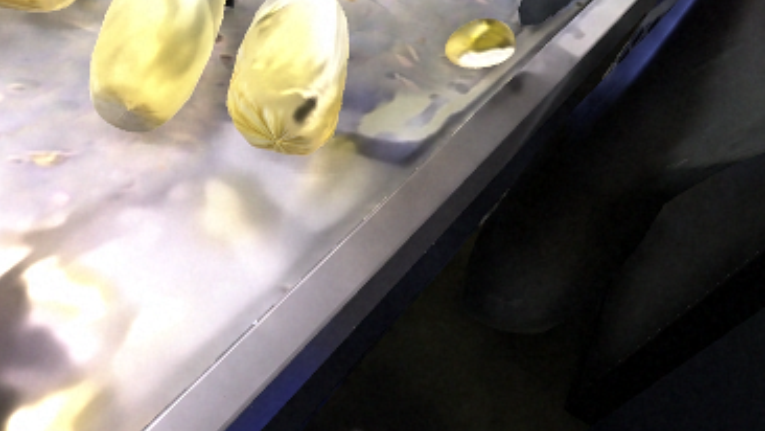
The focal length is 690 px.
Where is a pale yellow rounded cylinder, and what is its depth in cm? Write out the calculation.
Pixel: (155, 5)
Edge pixels: (108, 6), (208, 56)
Span in the image = sqrt((208 - 108)^2 + (56 - 6)^2) = 112 px
Physical span ≈ 5.0 cm
Depth = focal length * physical span / span in the image = 690 * 5.0 / 112 = 30.8 cm
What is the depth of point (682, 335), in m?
0.90
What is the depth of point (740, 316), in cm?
83.7
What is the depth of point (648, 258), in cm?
114.6
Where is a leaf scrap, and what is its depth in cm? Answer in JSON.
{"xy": [462, 49], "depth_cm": 37.8}
